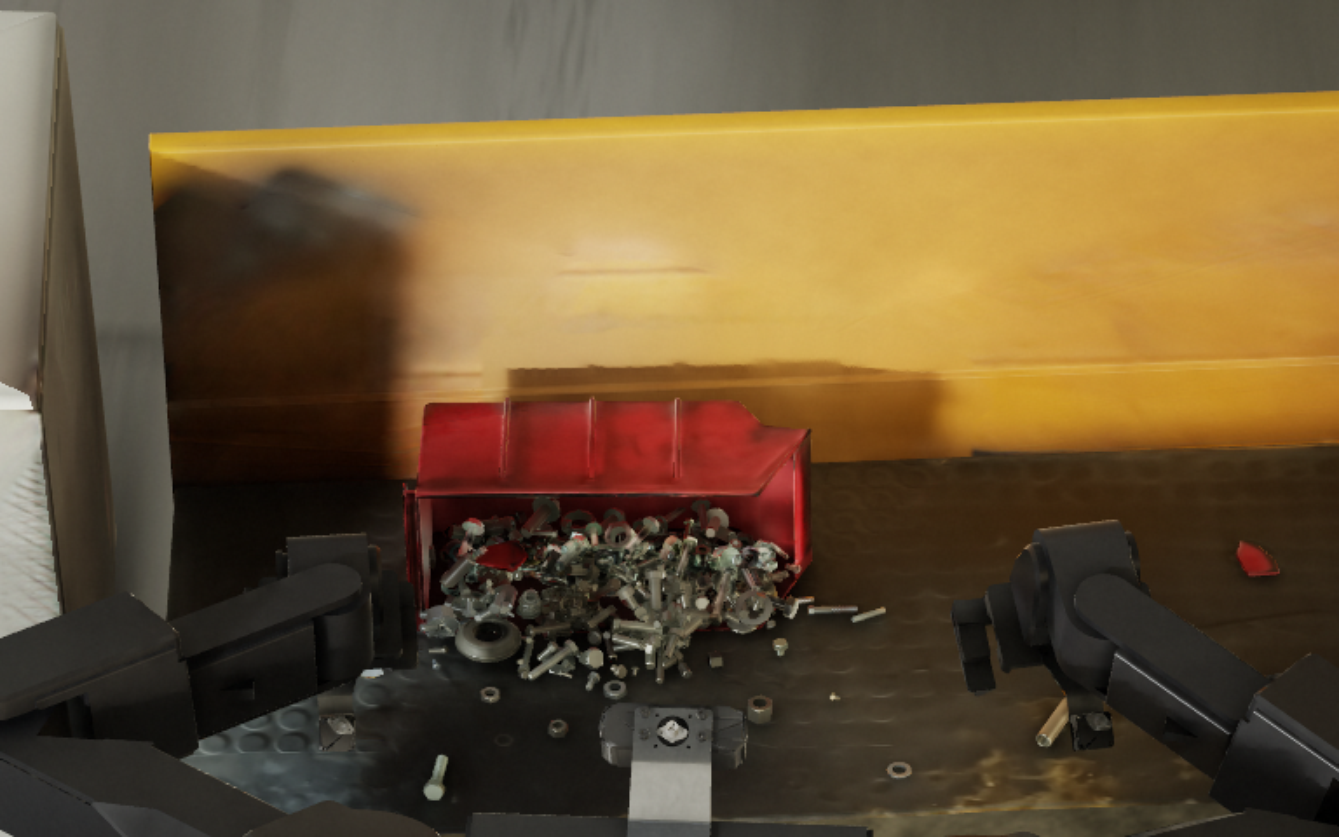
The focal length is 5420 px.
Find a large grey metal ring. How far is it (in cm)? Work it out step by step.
Pixel: (501, 626)
Edges: (455, 639), (521, 639)
Size in pixels = 521 − 455 = 66 px
Actual size ≈ 5.0 cm
Depth = focal length × actual size / size in pixels = 5420 × 5.0 / 66 = 410.6 cm
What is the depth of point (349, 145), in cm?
408.2
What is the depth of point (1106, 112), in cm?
411.1
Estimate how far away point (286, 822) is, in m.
3.482
